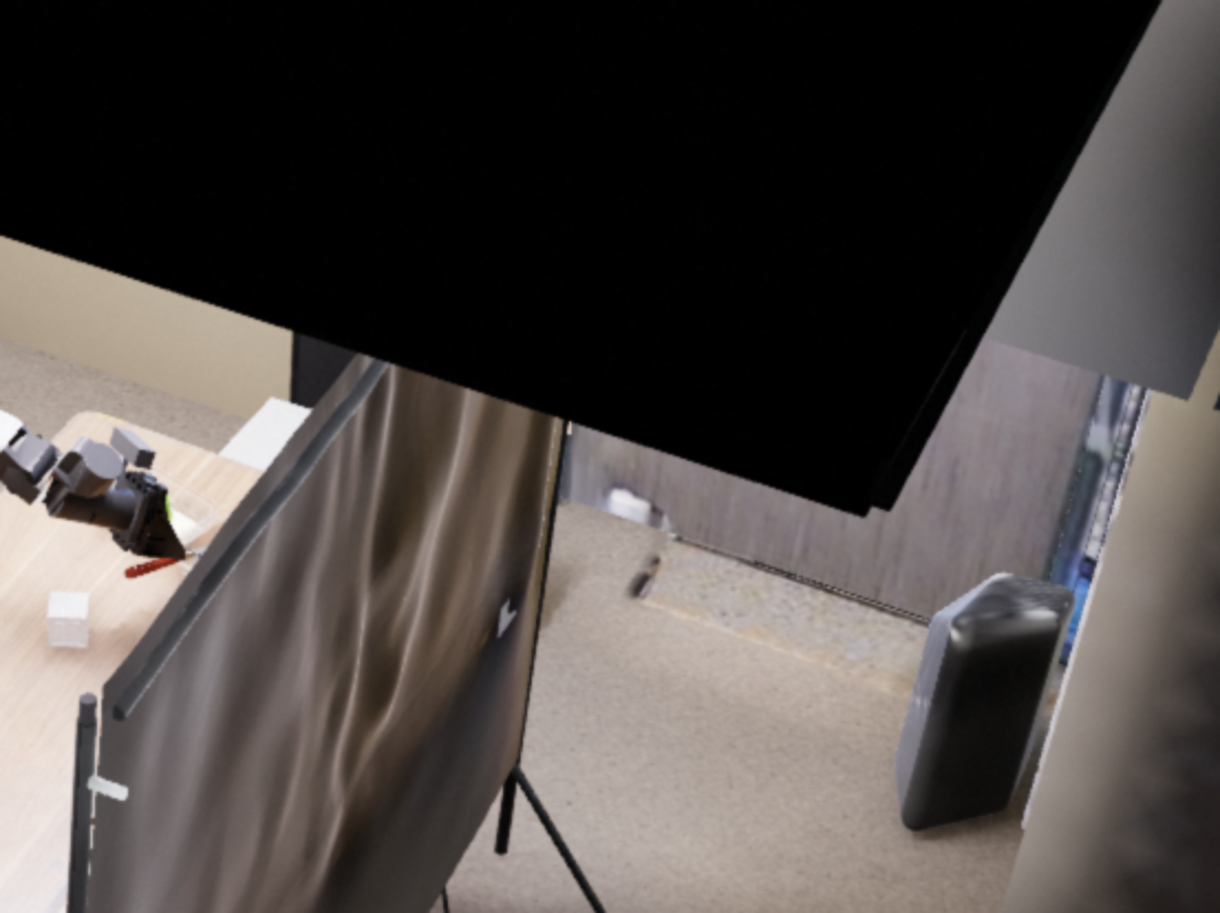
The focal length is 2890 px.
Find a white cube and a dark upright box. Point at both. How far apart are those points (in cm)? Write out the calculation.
White cube: pixel (73, 631), depth ≈ 390.6 cm
Dark upright box: pixel (978, 691), depth ≈ 486.3 cm
Offset in the image plane ≈ 137.1 cm
Depth offset = 486.3 − 390.6 = 95.7 cm
Total distance = √(offset in the image plane² + depth offset²) = √(137.1² + 95.7²) = 167.2 cm
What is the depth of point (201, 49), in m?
2.042
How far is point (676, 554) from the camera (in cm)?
555.8
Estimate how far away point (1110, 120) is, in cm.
216.2
